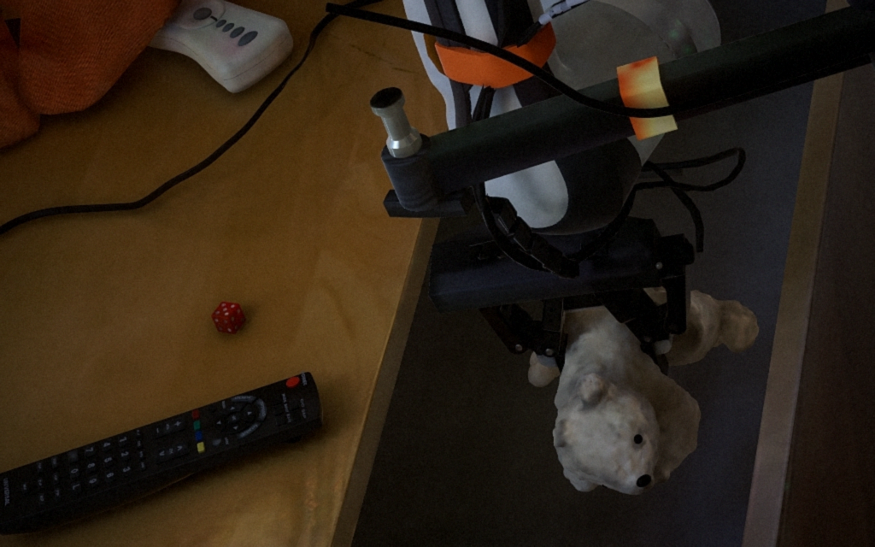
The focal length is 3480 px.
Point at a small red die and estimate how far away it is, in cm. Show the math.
Location: (225, 320)
Edges: (217, 331), (239, 304)
Size in the image = √((239 − 217)² + (331 − 304)²) = 35 px
Real size ≈ 2.3 cm
Depth = focal length × real size ÷ size in the image = 3480 × 2.3 ÷ 35 = 228.7 cm
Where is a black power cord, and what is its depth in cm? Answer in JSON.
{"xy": [261, 109], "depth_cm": 232.6}
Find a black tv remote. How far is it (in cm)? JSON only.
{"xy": [232, 426], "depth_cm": 210.4}
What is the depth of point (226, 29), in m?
2.434
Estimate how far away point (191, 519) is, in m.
2.089
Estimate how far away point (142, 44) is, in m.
2.451
